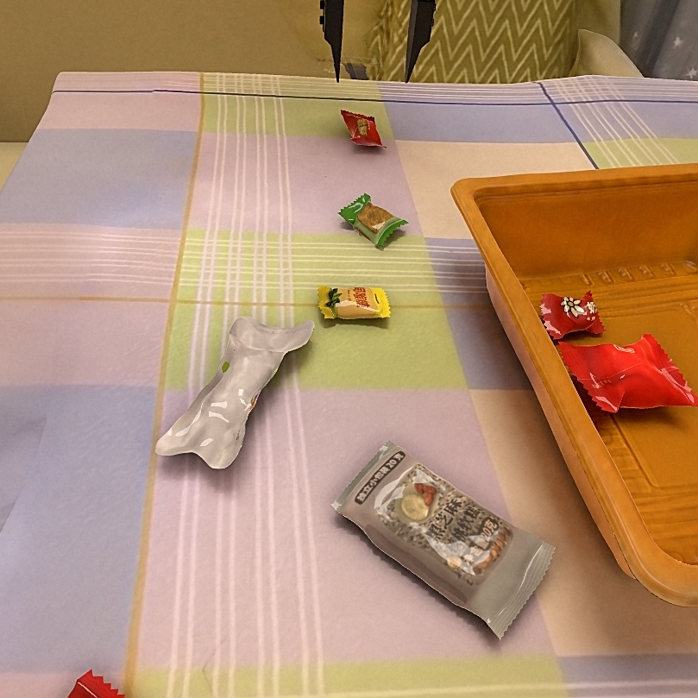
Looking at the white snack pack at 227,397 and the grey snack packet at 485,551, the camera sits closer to the grey snack packet.
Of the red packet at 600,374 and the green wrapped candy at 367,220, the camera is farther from the green wrapped candy.
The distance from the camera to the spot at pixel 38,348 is 33.1 cm.
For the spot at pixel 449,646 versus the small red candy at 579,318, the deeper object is the small red candy at 579,318.
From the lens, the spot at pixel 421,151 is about 51.5 cm away.
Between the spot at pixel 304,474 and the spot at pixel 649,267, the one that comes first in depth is the spot at pixel 304,474.
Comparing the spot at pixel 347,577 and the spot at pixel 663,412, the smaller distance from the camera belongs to the spot at pixel 347,577.
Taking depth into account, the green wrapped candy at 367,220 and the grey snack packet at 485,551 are 24.9 cm apart.
